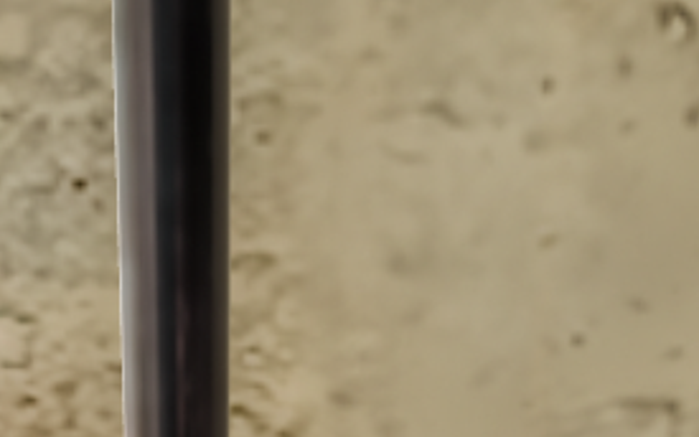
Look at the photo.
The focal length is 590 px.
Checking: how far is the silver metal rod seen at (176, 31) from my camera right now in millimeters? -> 56
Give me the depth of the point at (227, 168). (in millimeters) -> 62
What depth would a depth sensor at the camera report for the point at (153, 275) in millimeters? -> 57
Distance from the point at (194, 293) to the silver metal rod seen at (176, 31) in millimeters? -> 25
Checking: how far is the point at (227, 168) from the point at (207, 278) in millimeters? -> 12
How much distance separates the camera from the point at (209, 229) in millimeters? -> 59
